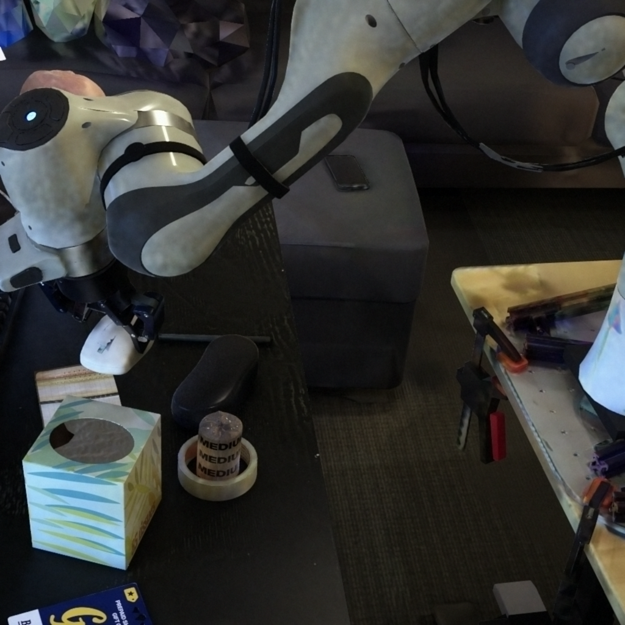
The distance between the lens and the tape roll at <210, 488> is 1.23m.
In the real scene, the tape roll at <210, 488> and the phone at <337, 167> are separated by 1.43m, point to point.
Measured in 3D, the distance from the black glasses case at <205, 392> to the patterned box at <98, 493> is 0.27m.
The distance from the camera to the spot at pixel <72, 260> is 1.01m.
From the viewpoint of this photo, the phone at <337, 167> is 2.54m away.
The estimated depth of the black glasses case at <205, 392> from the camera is 1.33m.
